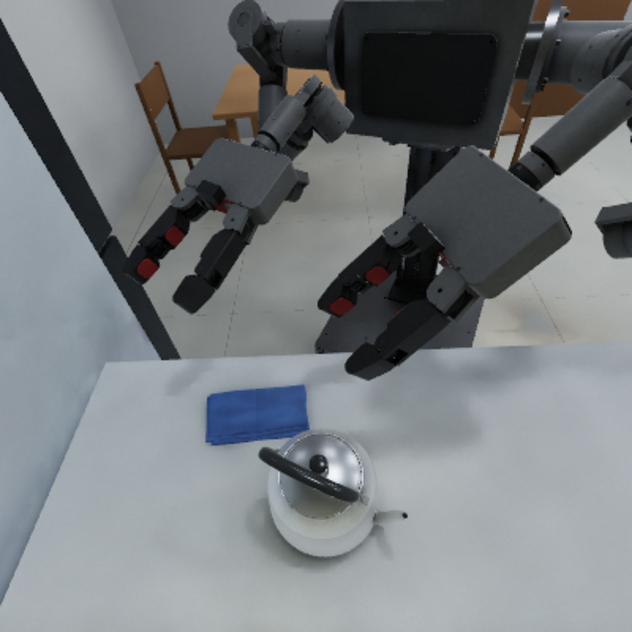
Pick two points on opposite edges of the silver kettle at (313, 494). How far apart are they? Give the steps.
Physical size ≈ 15.0 cm
Endpoints: (273, 516), (372, 463)
Size in pixels = sqrt((372 - 273)^2 + (516 - 463)^2) = 112 px
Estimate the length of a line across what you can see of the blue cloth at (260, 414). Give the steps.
Physical size ≈ 17.4 cm
Endpoints: (207, 419), (306, 410)
Size in pixels = sqrt((306 - 207)^2 + (419 - 410)^2) = 99 px
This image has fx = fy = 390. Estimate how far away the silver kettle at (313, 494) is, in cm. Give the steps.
Depth = focal length * physical size / size in pixels = 390 * 15.0 / 112 = 52.2 cm
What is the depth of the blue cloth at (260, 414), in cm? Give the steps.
Depth = focal length * physical size / size in pixels = 390 * 17.4 / 99 = 68.5 cm
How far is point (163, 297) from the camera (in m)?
2.25
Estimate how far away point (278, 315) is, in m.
2.08
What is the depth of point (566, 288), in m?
2.01
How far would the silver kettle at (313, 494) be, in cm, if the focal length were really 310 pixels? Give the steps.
Depth = focal length * physical size / size in pixels = 310 * 15.0 / 112 = 41.5 cm
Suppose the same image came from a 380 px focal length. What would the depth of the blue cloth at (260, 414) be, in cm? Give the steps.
Depth = focal length * physical size / size in pixels = 380 * 17.4 / 99 = 66.8 cm
